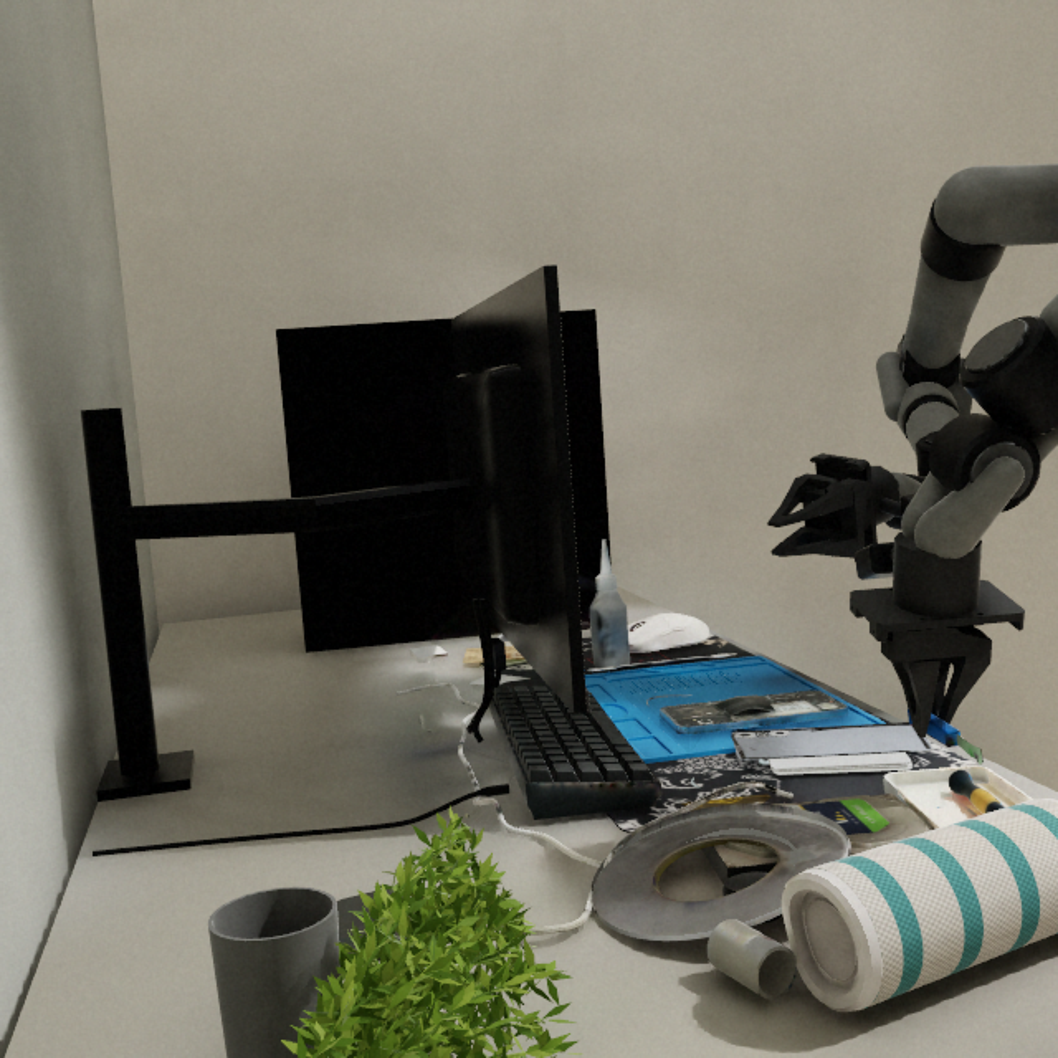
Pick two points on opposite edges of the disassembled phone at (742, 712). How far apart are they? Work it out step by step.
Physical span ≈ 16.9 cm
Endpoints: (664, 721), (839, 701)
Span in the image = sqrt((839 - 664)^2 + (721 - 701)^2) = 176 px
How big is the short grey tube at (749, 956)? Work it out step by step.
Physical span ≈ 4.8 cm
Endpoints: (711, 935), (793, 982)
Span in the image = sqrt((793 - 711)^2 + (982 - 935)^2) = 95 px
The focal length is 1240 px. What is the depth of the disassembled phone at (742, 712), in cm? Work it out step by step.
Distance = focal length * physical span / span in the image = 1240 * 16.9 / 176 = 119.1 cm
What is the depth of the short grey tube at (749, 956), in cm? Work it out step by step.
Distance = focal length * physical span / span in the image = 1240 * 4.8 / 95 = 62.7 cm
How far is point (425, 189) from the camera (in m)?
1.978
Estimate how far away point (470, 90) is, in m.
1.980
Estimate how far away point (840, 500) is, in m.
1.154
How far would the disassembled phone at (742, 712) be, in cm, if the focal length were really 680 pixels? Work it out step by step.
Distance = focal length * physical span / span in the image = 680 * 16.9 / 176 = 65.3 cm
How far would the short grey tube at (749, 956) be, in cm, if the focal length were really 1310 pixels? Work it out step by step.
Distance = focal length * physical span / span in the image = 1310 * 4.8 / 95 = 66.2 cm
